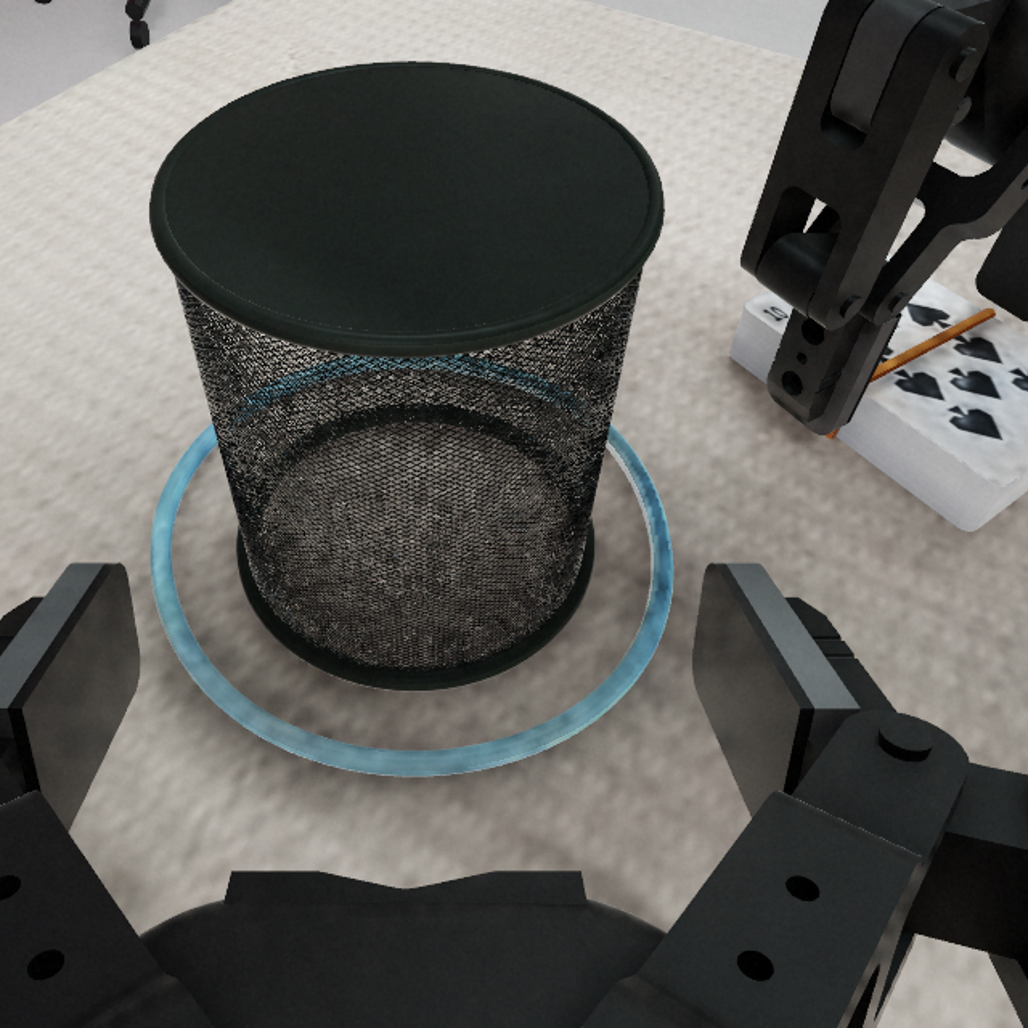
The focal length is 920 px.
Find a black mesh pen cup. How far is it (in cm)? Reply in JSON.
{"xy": [429, 188], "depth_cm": 15.1}
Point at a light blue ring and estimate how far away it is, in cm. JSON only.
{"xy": [636, 476], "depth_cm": 23.7}
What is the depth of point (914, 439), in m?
0.23
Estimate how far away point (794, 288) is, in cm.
18.8
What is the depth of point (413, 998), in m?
0.07
